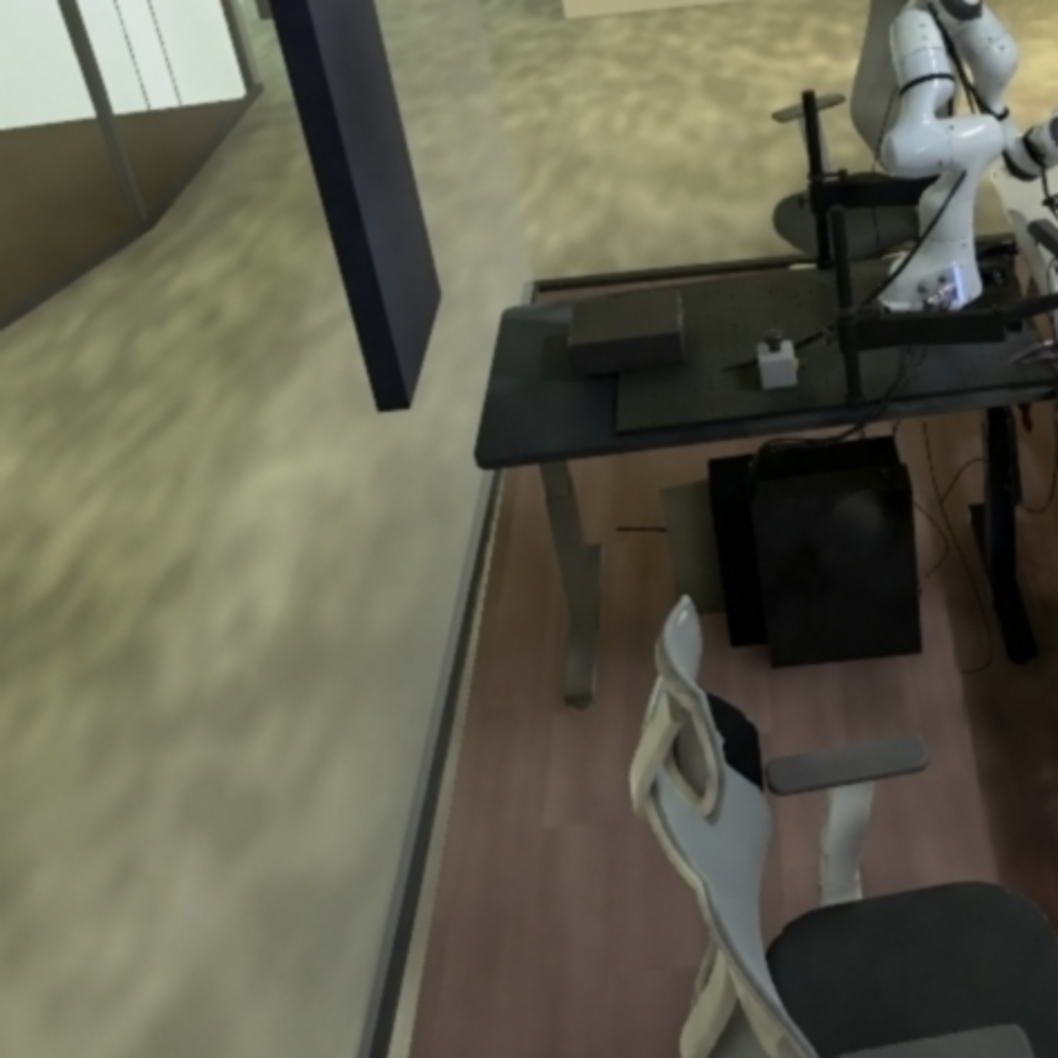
width (the dark grey box seen at column 613, row 327) (centimetres)	25
the dark grey box seen at column 613, row 327 z-depth (centimetres)	335
